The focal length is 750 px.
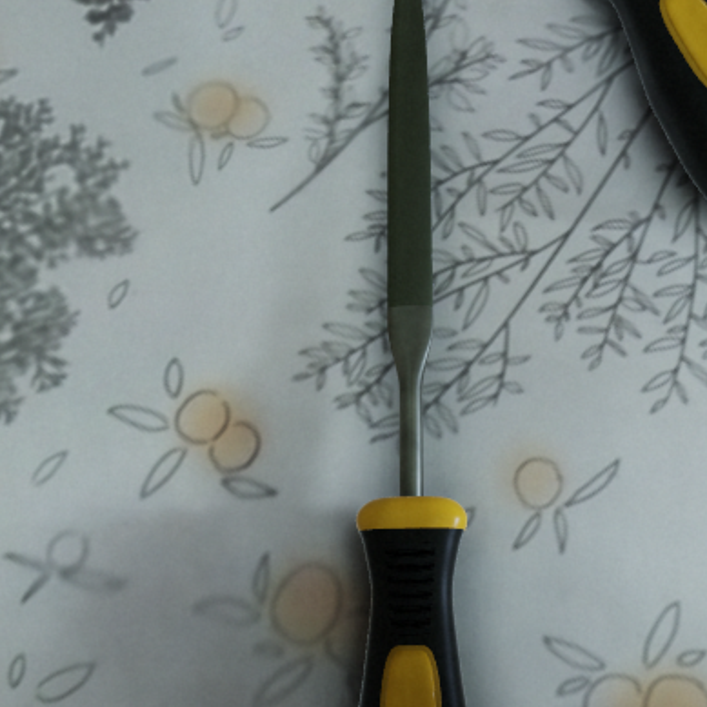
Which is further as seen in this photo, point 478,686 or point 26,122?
point 26,122

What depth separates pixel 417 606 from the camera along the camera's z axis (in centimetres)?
10.6

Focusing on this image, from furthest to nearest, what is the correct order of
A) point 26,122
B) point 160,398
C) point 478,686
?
point 26,122
point 160,398
point 478,686

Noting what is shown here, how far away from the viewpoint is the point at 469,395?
128mm

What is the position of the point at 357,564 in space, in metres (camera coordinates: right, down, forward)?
(0.001, 0.035, 0.121)

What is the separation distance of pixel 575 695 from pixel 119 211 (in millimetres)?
117

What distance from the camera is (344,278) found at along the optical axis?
0.451 ft

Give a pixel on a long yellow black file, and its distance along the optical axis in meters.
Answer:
(664, 19), 0.132 meters

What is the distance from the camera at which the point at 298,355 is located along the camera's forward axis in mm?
134

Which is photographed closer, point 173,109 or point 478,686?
point 478,686

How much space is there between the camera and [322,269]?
0.455ft

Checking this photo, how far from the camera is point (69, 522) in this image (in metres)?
0.129

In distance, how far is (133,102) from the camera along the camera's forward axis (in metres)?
0.154

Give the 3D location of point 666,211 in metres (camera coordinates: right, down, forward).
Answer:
(0.057, -0.025, 0.134)

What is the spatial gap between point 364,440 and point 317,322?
0.076 feet

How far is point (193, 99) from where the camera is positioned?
15.3 cm

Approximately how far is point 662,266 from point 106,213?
4.02 inches

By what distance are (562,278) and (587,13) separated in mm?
55
